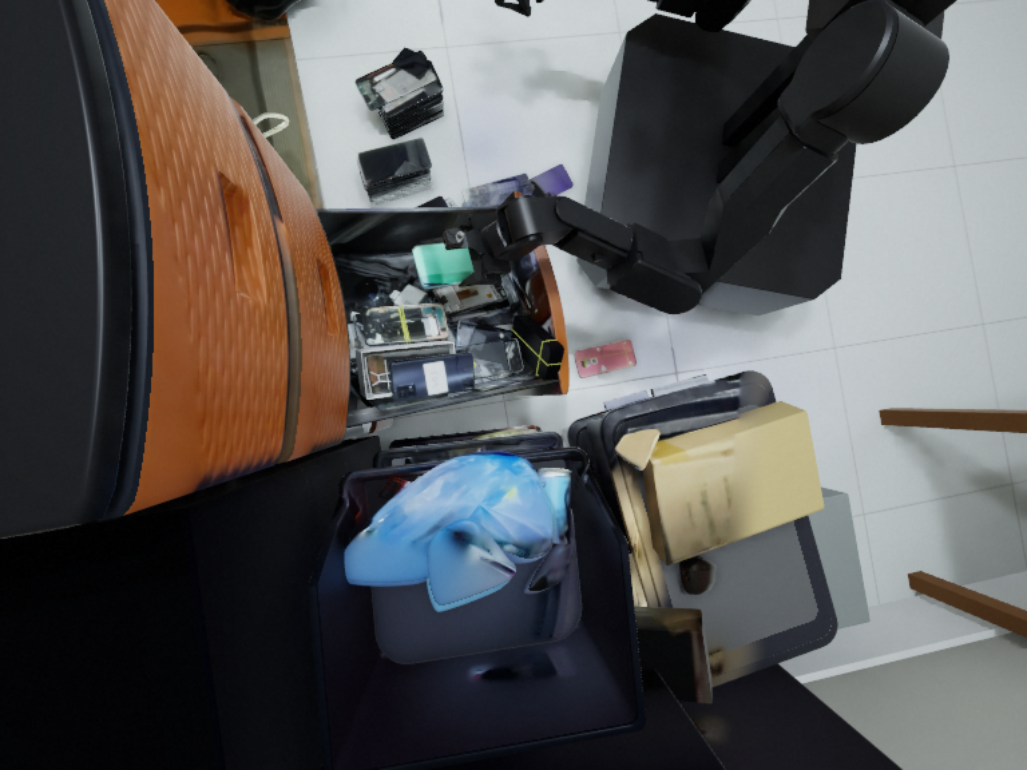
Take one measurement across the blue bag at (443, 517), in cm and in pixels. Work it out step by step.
Physical span ≈ 26.8 cm
Edges: (355, 535), (546, 498)
Span in pixels = √((546 - 355)² + (535 - 498)²) = 195 px
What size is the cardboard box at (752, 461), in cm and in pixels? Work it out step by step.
Physical span ≈ 26.0 cm
Edges: (646, 500), (812, 439)
Span in pixels = √((812 - 646)² + (500 - 439)²) = 177 px
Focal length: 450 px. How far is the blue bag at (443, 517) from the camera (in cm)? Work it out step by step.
Distance = focal length · physical span / span in pixels = 450 · 26.8 / 195 = 61.8 cm
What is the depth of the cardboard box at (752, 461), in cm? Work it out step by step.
Distance = focal length · physical span / span in pixels = 450 · 26.0 / 177 = 66.1 cm
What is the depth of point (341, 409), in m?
0.681
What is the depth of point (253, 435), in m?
0.411
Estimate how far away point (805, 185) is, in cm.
63.2
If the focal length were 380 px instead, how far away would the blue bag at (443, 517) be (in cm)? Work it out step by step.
Distance = focal length · physical span / span in pixels = 380 · 26.8 / 195 = 52.2 cm
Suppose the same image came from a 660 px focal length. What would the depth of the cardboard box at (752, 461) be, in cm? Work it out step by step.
Distance = focal length · physical span / span in pixels = 660 · 26.0 / 177 = 96.9 cm
